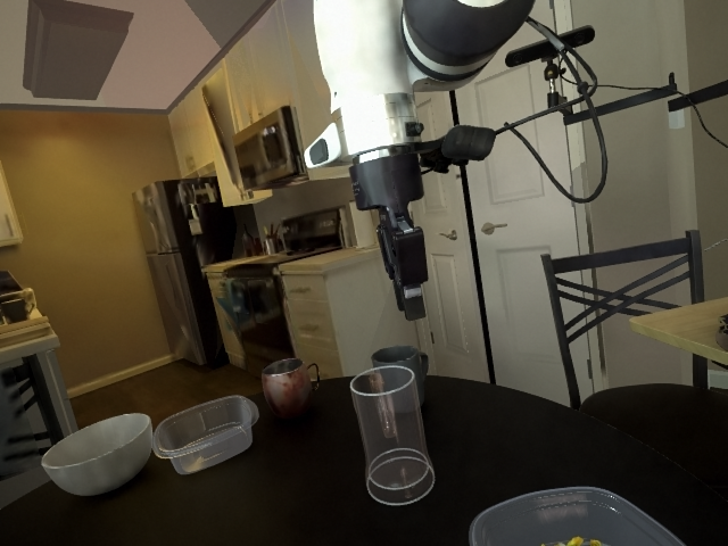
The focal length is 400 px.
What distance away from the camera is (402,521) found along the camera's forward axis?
48.3cm

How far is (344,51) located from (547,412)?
606 millimetres

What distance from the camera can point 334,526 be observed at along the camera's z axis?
49.6cm

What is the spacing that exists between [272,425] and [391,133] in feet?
2.04

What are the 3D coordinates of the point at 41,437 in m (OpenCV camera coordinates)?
(-0.964, 0.492, 1.194)

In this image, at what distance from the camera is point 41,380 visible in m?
1.20

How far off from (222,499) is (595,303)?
1.25 m

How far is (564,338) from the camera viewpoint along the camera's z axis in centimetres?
127.4

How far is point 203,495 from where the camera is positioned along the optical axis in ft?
1.99

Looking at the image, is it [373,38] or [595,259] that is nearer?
[373,38]

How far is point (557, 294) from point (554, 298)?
1.8 cm

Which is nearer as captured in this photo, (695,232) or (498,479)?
(498,479)

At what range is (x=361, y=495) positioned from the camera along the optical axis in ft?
1.77

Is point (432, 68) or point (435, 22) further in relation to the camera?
point (432, 68)

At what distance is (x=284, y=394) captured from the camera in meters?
0.77

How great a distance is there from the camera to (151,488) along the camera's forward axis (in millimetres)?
648

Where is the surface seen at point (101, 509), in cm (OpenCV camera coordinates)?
(-40.6, 36.6, 61.9)
